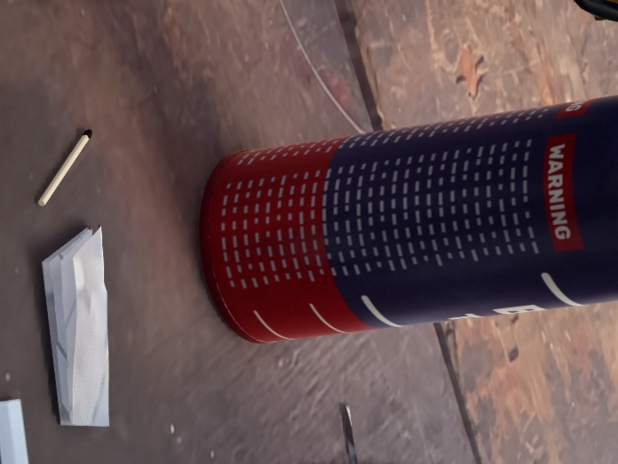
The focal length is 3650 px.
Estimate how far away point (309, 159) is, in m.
1.185
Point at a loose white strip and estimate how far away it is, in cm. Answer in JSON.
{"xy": [8, 418], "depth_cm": 109.2}
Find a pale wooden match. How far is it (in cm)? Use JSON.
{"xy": [51, 187], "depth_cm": 112.4}
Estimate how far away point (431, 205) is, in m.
1.147
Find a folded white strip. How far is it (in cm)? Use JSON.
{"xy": [83, 307], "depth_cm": 111.6}
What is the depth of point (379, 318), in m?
1.179
